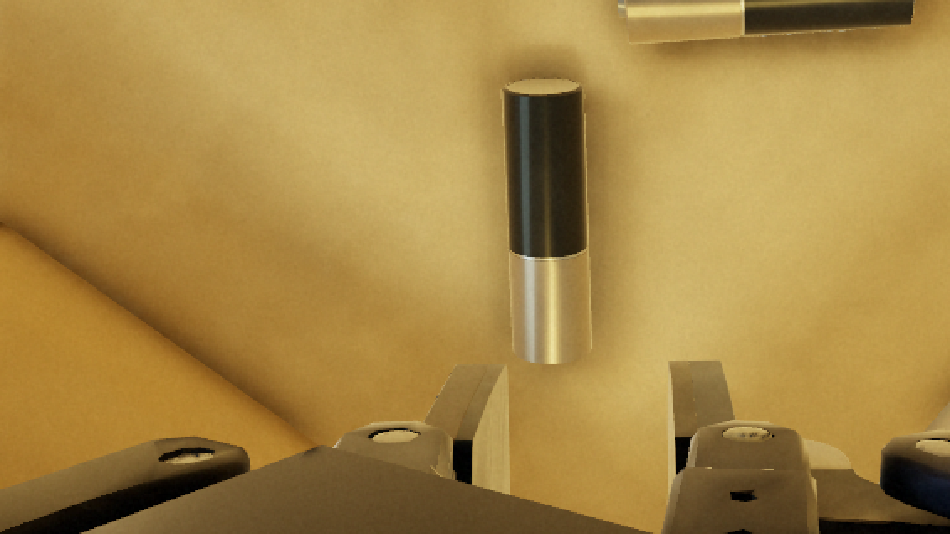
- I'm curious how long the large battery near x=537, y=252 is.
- ~5.0 cm
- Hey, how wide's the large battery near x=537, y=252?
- ~1.4 cm
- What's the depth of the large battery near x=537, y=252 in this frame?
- ~24.3 cm
